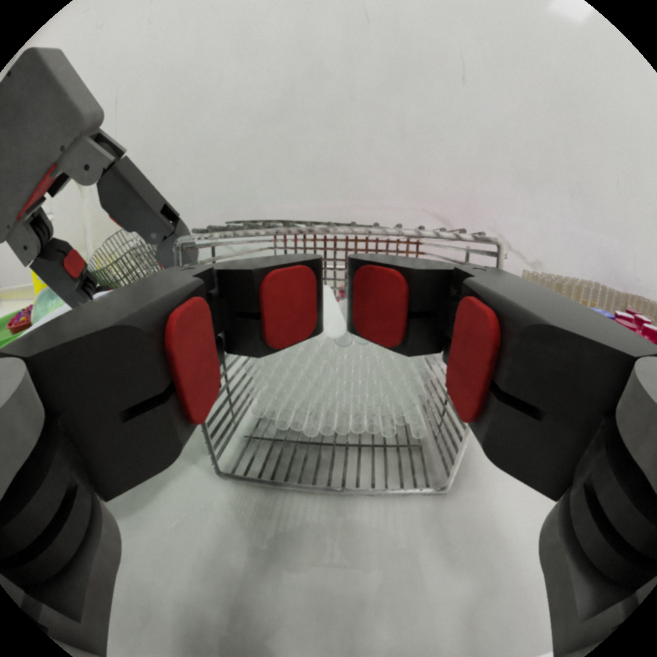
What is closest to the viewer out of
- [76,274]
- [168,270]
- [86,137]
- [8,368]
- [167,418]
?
[8,368]

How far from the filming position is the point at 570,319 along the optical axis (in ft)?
0.161

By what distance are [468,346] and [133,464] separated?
0.094m

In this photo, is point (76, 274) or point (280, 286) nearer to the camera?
point (280, 286)

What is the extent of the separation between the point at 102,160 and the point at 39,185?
0.235 feet

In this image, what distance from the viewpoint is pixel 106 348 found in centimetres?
4.6

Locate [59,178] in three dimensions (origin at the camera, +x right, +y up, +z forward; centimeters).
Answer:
(-27.3, 15.3, 17.0)

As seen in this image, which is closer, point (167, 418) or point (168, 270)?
point (167, 418)

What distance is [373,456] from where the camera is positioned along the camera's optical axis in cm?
18.8

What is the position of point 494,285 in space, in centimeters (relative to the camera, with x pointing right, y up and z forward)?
(5.0, 1.3, 7.7)

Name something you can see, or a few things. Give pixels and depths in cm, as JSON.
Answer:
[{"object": "cylindrical wire basket", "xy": [98, 278], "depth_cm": 41.0}, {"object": "metal wire rack", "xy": [439, 489], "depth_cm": 15.3}]

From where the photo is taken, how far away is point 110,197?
0.182 meters

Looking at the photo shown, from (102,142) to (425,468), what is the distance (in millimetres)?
381

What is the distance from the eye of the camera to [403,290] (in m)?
0.109

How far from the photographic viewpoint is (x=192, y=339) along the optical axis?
7.1 cm

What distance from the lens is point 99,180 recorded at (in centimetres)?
16.7

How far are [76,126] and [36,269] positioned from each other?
163 mm

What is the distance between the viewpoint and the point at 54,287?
8.35 inches
